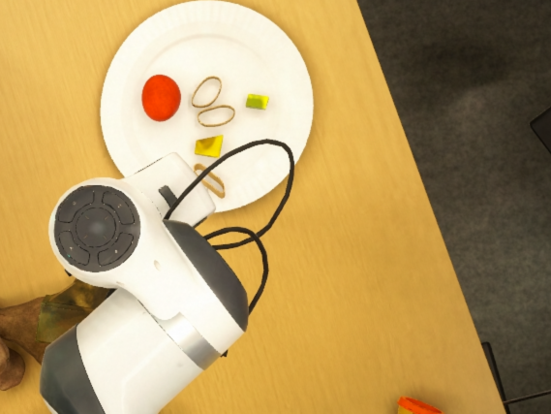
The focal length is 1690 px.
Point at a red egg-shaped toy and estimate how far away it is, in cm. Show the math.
Position in the image: (156, 107)
Endpoints: (161, 74), (161, 122)
Apparent size = 122 - 74 = 48 px
Actual size ≈ 5.1 cm
Depth = focal length · actual size / apparent size = 1690 · 5.1 / 48 = 179.6 cm
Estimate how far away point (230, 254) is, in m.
1.787
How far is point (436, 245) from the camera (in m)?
1.775
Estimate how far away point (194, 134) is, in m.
1.807
